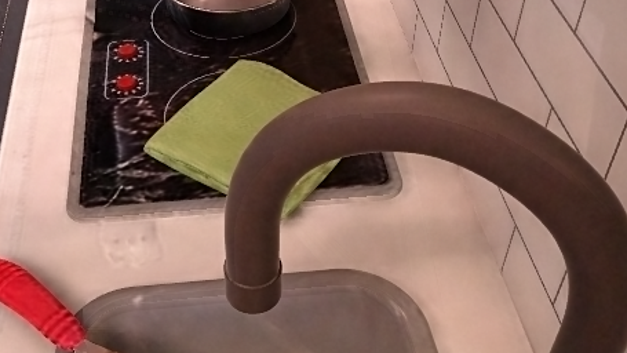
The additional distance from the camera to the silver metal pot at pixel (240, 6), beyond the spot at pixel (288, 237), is 15.7cm.
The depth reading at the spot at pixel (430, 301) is 41.5cm.
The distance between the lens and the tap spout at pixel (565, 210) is 22.9cm.
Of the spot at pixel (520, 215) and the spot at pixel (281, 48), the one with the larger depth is the spot at pixel (281, 48).
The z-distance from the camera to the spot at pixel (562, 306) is 35.9cm.
